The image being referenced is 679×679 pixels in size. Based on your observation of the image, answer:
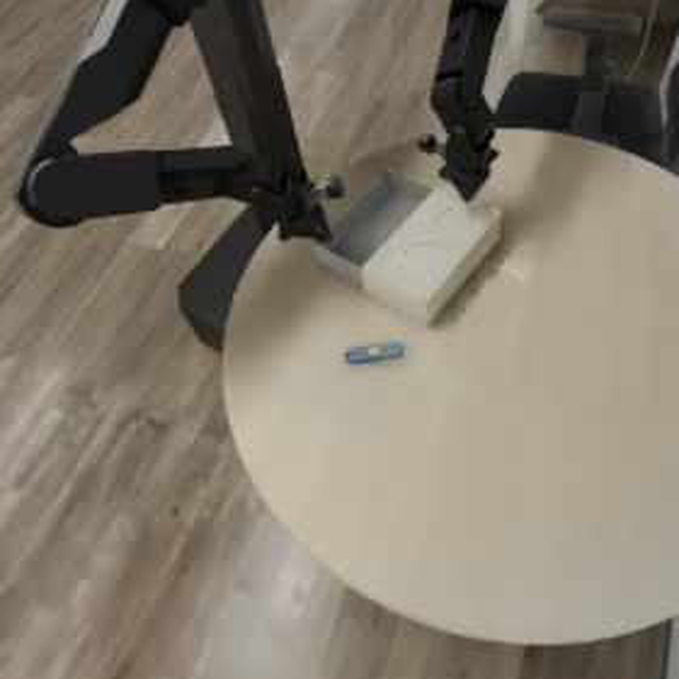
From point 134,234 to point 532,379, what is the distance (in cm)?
176.9

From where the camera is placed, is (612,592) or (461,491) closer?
(612,592)

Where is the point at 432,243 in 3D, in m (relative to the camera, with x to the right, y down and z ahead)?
(0.172, -0.182, 1.115)

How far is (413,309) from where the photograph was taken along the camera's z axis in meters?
1.090

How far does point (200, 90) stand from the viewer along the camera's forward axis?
8.951 ft

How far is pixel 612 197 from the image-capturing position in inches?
47.30

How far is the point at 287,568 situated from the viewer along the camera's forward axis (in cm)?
166.0

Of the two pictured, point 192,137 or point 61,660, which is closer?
point 61,660

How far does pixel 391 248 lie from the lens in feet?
3.678

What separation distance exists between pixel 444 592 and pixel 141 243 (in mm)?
1815

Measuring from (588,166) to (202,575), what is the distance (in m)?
1.383

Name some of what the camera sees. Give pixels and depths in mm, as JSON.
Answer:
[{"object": "drawer box", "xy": [428, 258], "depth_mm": 1101}]

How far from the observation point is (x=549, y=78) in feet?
5.851

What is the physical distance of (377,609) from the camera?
5.195ft

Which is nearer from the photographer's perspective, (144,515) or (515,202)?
(515,202)

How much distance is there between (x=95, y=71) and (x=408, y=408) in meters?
0.689

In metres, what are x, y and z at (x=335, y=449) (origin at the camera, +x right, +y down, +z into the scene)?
(-0.005, 0.173, 1.021)

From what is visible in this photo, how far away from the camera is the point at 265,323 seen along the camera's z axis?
116.5 centimetres
